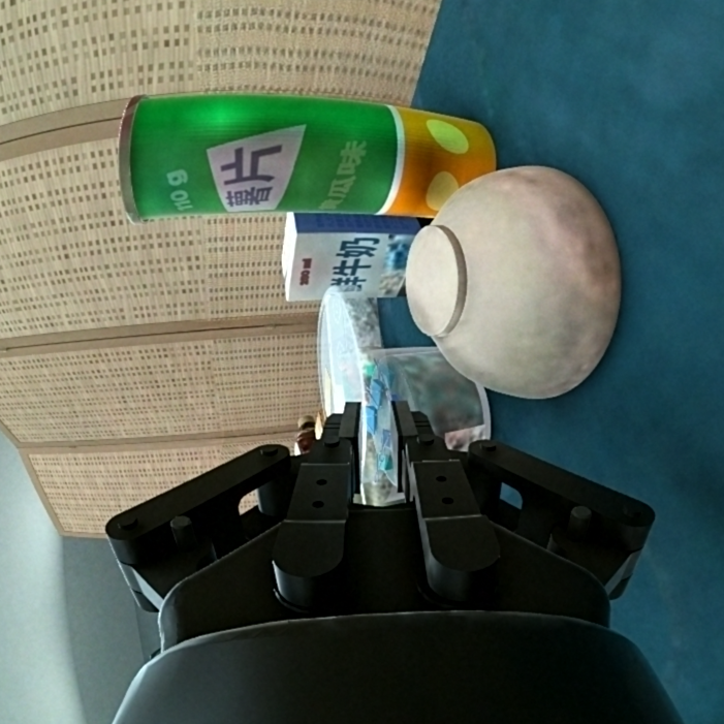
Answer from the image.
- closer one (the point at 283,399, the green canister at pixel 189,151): The green canister at pixel 189,151.
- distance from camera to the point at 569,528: 7.6 centimeters.
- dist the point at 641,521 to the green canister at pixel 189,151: 20.7 centimeters.
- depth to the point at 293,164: 16.6 centimeters.
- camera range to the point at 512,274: 13.6 centimeters.
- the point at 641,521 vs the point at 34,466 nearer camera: The point at 641,521.
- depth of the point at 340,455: 11.0 centimeters.
